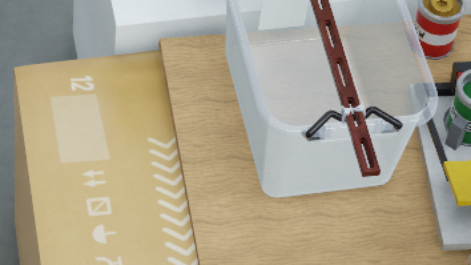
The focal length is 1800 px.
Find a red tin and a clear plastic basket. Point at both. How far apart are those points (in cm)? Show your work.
Red tin: pixel (435, 36), depth ≈ 202.8 cm
Clear plastic basket: pixel (313, 95), depth ≈ 201.3 cm
Gap in the image plane ≈ 15.4 cm
Depth gap = 202.8 - 201.3 = 1.5 cm
Distance = sqrt(gap in the image plane^2 + depth gap^2) = sqrt(15.4^2 + 1.5^2) = 15.5 cm
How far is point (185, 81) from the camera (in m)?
2.018
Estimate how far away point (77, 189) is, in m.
1.930
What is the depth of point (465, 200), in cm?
183.4
